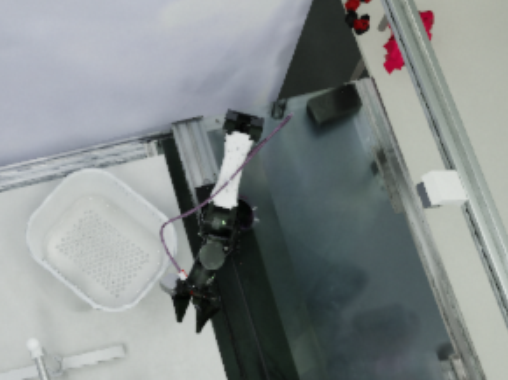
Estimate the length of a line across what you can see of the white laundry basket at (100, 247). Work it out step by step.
Actual size ≈ 35.0 cm
Opposite edges: (49, 195), (155, 283)
Apparent size = √((155 − 49)² + (283 − 195)²) = 138 px
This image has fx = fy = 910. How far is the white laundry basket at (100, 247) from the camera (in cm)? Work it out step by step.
Distance from the camera = focal length × actual size ÷ apparent size = 910 × 35.0 ÷ 138 = 230.8 cm
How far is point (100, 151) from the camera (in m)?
2.53
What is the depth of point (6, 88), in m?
2.07
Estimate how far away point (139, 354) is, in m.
2.32
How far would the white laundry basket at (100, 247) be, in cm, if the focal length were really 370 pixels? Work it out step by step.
Distance from the camera = focal length × actual size ÷ apparent size = 370 × 35.0 ÷ 138 = 93.8 cm
